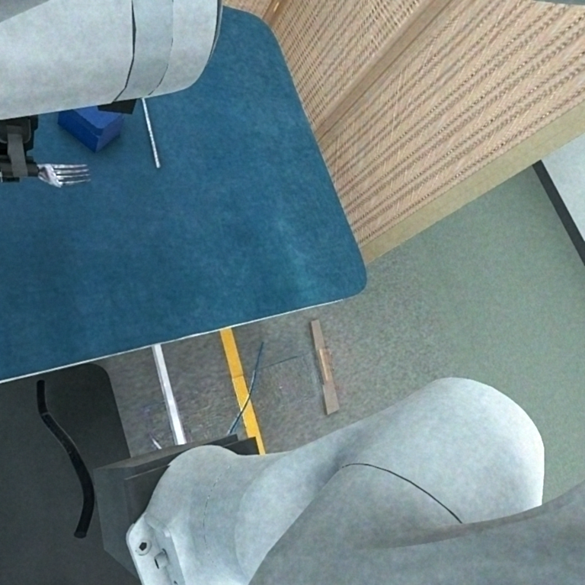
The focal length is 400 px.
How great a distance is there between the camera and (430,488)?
21.0cm

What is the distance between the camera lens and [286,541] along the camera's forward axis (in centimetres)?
20.8

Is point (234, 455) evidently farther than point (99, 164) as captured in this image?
No

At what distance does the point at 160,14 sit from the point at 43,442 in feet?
3.283

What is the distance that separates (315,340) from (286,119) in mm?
899

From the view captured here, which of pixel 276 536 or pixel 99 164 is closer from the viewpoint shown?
pixel 276 536

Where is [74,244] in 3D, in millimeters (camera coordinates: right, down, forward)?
(-294, -65, 543)

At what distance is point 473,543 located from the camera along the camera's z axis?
0.154m

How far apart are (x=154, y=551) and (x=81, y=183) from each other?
0.486m

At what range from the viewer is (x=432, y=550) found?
0.160 meters

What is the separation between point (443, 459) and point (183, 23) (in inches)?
10.00

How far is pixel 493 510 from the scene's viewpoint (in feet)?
0.692

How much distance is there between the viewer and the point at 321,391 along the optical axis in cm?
151.2

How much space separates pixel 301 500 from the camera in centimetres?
30.5

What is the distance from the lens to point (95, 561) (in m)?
0.878

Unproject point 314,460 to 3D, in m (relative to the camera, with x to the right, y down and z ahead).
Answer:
(0.016, 0.127, 0.305)

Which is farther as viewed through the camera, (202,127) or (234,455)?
(202,127)

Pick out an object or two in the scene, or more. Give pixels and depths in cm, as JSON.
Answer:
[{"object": "silver fork", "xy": [47, 174], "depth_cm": 41.8}, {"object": "brown slat", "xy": [322, 372], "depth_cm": 153.1}]
